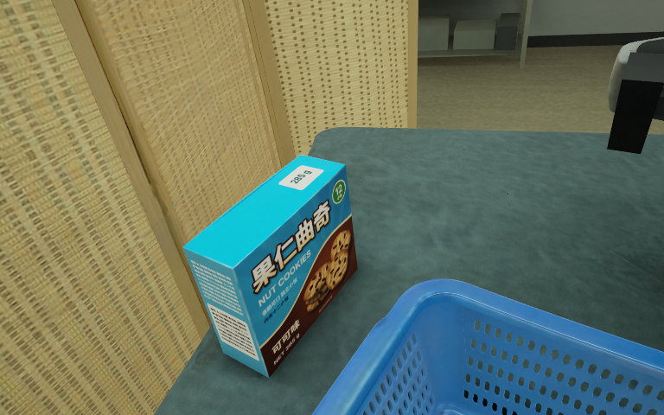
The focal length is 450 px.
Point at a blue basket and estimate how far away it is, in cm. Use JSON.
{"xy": [446, 339], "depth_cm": 34.6}
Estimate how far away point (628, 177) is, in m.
0.606
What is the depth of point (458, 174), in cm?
66.1
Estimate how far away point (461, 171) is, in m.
0.666
